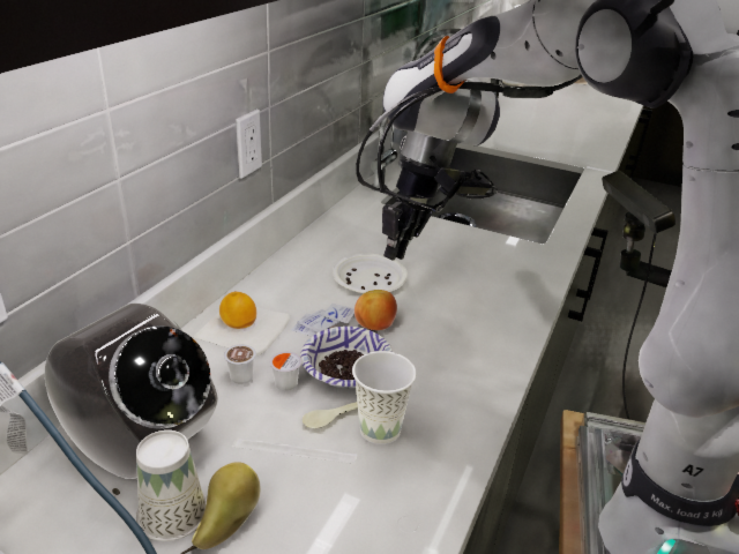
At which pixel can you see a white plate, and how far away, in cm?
(397,270), 136.0 cm

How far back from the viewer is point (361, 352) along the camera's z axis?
1.133m

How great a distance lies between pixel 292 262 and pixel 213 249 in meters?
0.213

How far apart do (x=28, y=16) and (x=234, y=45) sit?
2.504ft

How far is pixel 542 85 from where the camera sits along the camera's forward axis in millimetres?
857

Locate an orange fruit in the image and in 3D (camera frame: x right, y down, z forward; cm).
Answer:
(239, 314), at (-22.6, 6.5, 115.5)

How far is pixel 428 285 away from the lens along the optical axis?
1331 millimetres

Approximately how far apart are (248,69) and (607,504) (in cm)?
91.1

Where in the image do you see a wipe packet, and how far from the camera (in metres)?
(316, 326), 1.188 metres

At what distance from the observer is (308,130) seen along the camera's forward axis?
144.3cm

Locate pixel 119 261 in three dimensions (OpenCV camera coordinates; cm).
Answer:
(-38.0, -2.4, 101.1)

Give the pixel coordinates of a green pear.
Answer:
(217, 524)

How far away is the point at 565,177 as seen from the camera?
1.941 metres

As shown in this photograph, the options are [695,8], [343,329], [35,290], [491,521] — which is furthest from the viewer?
[491,521]

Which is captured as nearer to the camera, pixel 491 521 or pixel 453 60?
pixel 453 60

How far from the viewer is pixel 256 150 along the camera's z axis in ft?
4.114

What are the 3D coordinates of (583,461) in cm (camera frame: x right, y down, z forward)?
(33.1, 28.5, 102.7)

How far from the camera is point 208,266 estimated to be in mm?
1198

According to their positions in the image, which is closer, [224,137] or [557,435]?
[224,137]

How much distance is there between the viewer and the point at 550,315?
4.138 feet

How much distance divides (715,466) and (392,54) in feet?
4.319
